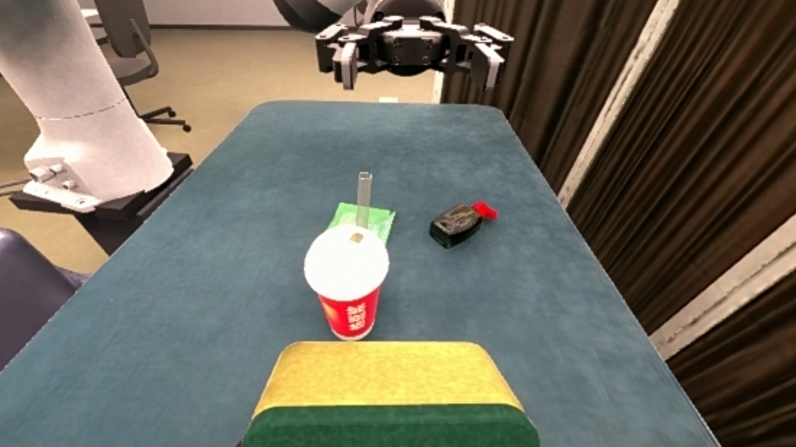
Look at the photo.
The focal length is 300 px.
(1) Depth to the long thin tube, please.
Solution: The z-distance from the camera to the long thin tube is 26.1 cm.
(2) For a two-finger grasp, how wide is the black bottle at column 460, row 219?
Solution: The width across the black bottle at column 460, row 219 works out to 5.2 cm.
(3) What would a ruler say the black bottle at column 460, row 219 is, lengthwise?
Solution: Along its longest axis, the black bottle at column 460, row 219 measures 7.9 cm.
